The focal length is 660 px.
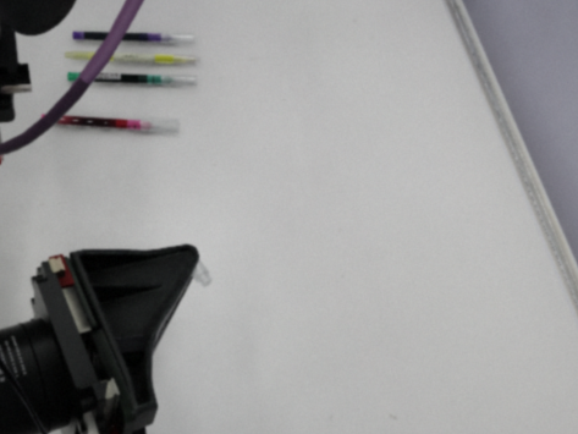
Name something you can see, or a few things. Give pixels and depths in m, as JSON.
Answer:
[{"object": "yellow pen", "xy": [141, 56], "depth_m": 0.742}]

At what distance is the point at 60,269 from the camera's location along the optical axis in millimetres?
341

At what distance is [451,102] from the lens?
2.568 feet

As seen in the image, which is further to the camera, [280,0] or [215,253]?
[280,0]

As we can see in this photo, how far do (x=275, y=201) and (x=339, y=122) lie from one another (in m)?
0.139

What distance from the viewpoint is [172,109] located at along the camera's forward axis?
0.712m

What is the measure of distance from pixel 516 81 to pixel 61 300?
25.17 inches

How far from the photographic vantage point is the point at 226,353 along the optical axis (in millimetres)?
552

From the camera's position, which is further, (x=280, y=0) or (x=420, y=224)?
(x=280, y=0)

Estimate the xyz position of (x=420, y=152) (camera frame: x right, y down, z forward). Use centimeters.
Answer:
(14.6, -7.2, 72.5)

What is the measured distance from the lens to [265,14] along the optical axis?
837mm

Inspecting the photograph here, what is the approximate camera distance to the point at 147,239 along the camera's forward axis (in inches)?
23.94

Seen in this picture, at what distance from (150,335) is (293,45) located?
543 mm

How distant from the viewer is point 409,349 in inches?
22.77

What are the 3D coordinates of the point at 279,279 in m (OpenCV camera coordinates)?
(-0.009, 0.057, 0.602)

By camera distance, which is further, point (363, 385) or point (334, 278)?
point (334, 278)

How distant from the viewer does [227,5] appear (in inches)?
32.97

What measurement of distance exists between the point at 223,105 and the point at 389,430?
15.16 inches
